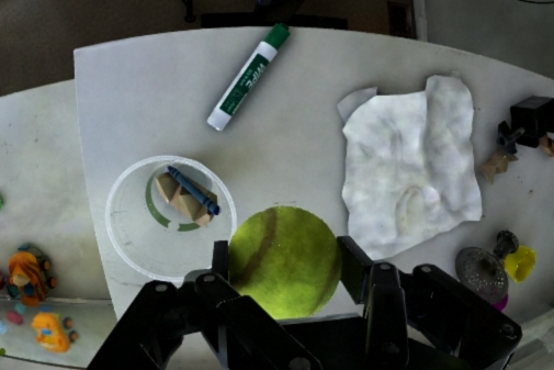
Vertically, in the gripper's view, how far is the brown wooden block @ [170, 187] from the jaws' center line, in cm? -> 0.4cm up.
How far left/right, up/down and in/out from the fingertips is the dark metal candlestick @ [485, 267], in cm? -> 33.2cm to the right, 10.9cm down, 13.1cm forward.
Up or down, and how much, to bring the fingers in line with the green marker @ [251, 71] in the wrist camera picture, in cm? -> 11.3cm up.
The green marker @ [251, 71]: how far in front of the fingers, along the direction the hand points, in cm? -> 13.6cm.
